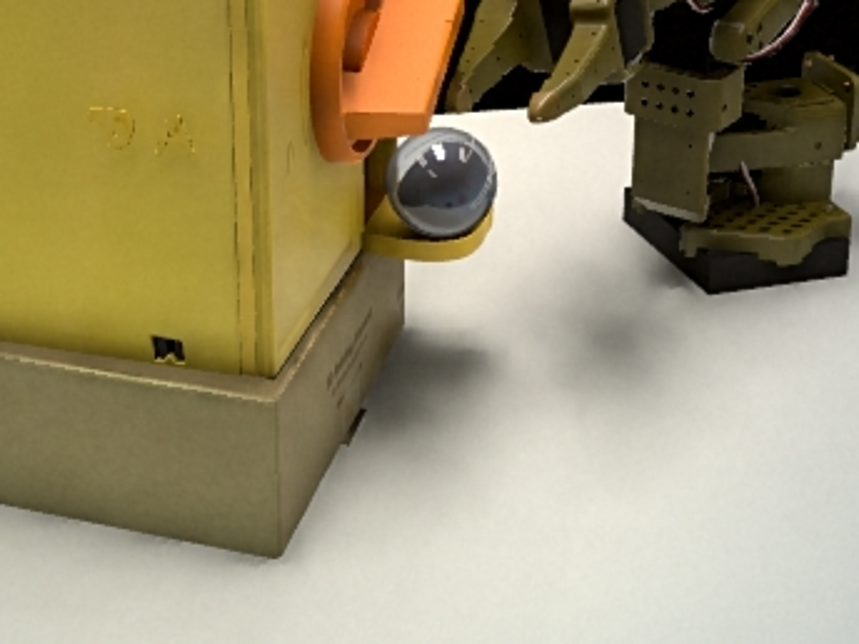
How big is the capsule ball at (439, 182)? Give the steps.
Real span ~ 5.0 cm
Edge pixels: (384, 182), (496, 182)
Span in pixels = 496 - 384 = 112 px
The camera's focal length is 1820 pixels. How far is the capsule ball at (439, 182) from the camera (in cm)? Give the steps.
Depth = focal length * real span / span in pixels = 1820 * 5.0 / 112 = 81.2 cm
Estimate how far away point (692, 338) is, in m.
0.89
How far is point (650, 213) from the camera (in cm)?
98.3
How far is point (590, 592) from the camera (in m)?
0.69
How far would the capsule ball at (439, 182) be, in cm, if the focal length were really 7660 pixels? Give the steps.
Depth = focal length * real span / span in pixels = 7660 * 5.0 / 112 = 342.0 cm
